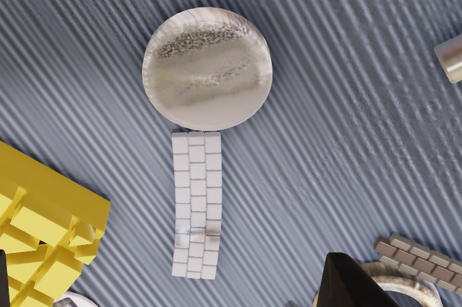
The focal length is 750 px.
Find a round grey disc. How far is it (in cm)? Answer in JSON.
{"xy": [196, 79], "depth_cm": 18.4}
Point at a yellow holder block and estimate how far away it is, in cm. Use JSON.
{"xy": [17, 218], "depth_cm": 19.3}
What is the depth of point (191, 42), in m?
0.180
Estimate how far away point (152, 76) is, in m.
0.184
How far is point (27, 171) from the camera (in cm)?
20.2
